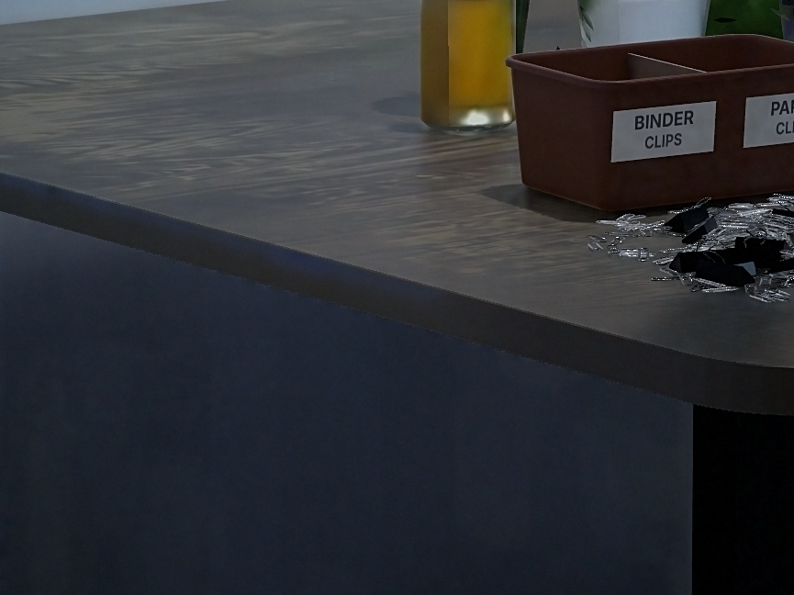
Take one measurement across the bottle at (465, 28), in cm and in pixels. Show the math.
Actual span ~ 6.9 cm
Endpoints: (420, 28), (515, 28)
Span in the image = 515 - 420 = 95 px
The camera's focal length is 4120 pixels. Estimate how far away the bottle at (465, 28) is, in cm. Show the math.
Distance from the camera = focal length * actual span / span in the image = 4120 * 6.9 / 95 = 299.2 cm
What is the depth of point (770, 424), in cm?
242.8
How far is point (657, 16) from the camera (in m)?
3.010
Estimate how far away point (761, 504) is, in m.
2.442
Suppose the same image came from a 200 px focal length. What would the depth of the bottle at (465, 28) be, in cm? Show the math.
Distance from the camera = focal length * actual span / span in the image = 200 * 6.9 / 95 = 14.5 cm
